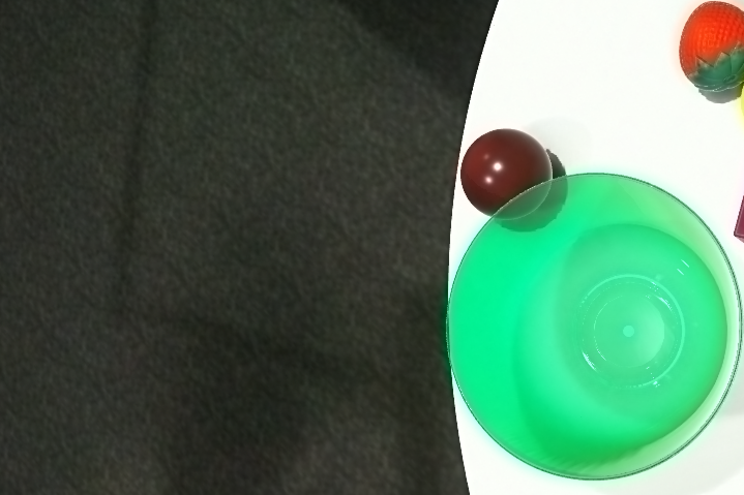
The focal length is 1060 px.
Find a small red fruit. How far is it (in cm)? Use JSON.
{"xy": [725, 59], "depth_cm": 56.0}
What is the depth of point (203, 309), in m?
1.59
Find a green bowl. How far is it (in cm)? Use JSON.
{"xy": [632, 325], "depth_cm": 59.9}
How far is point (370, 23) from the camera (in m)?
1.54
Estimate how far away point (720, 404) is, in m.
0.49
